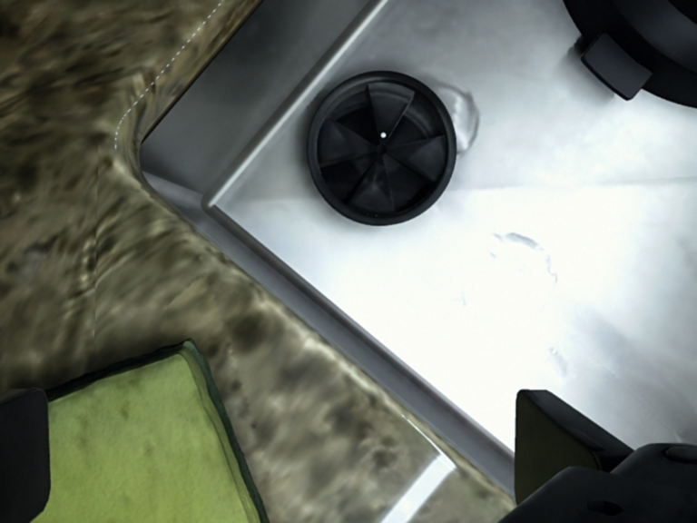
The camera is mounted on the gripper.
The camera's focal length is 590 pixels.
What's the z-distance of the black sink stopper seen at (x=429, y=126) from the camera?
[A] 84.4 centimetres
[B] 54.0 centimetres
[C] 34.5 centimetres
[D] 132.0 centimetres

C

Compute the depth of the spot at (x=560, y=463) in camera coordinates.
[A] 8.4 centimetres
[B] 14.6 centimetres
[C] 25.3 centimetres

A

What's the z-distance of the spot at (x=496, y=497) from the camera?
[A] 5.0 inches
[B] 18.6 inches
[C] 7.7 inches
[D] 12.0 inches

C

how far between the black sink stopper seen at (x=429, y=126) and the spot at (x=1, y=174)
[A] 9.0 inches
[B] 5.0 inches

A

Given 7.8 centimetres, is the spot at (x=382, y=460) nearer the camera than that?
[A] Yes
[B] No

B

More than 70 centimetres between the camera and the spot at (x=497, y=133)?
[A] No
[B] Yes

A

